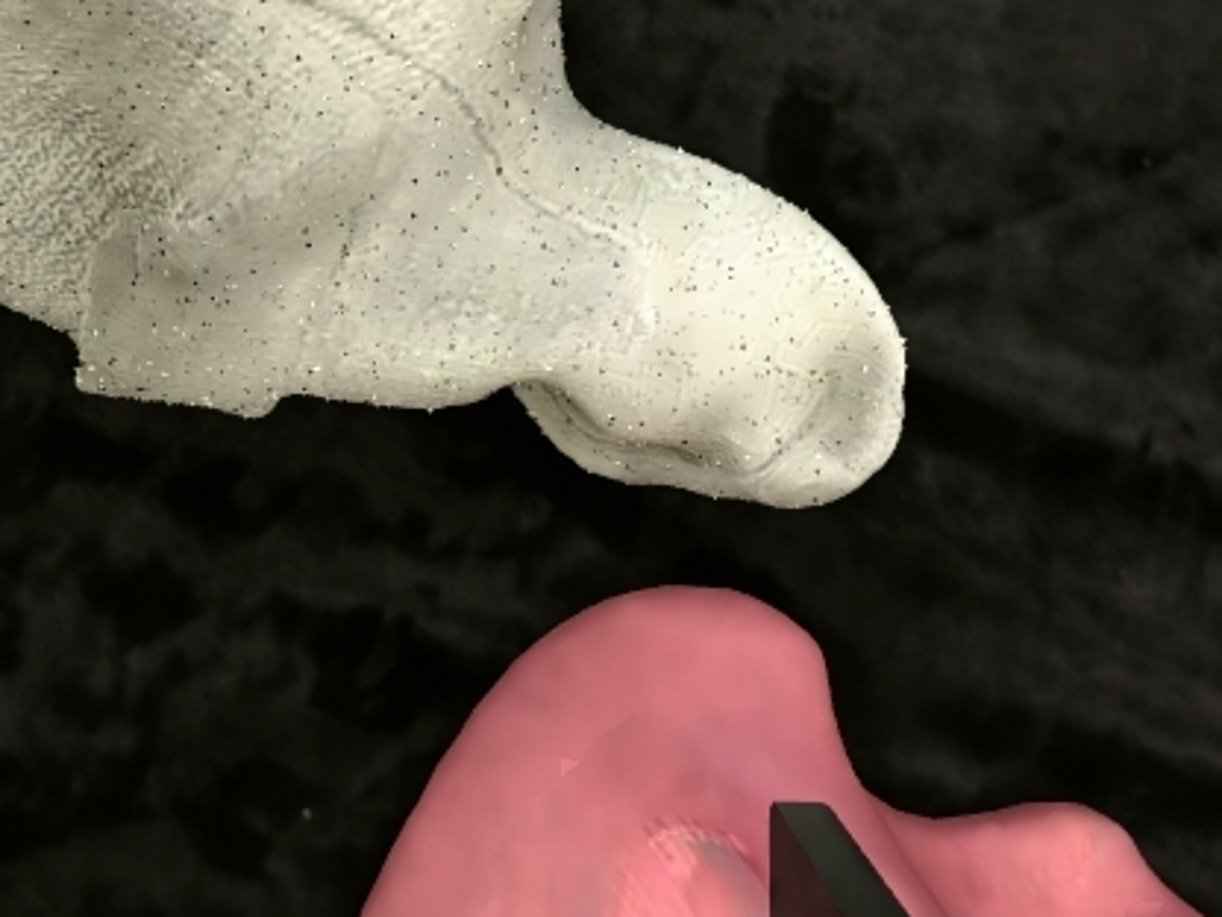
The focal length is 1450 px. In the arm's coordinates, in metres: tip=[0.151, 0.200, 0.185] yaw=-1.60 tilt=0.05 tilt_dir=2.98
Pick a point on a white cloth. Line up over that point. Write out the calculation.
White cloth: pixel (80, 4)
Going straight down, the gripper lands at: (414, 592)
Gap right in the picture ≈ -0.049 m
Gap up in the picture ≈ 0.108 m
Picture right, in the arm's axes = (cos(yaw), sin(yaw)) = (cos(-1.60), sin(-1.60)) = (-0.029, -1.000)
Picture up, in the arm's axes = (-sin(yaw), cos(yaw)) = (1.000, -0.029)
Move = gap right * picture right + gap up * picture up = -0.049 * (-0.029, -1.000) + 0.108 * (1.000, -0.029) = (0.109, 0.046) m
Goal = tip + move = (0.151, 0.200) + (0.109, 0.046) = (0.260, 0.246) m
Length of the move = sqrt(0.109^2 + 0.046^2) = 0.118 m
Lined up already (within 0.02 m)? 0.118 >= 0.02, so no
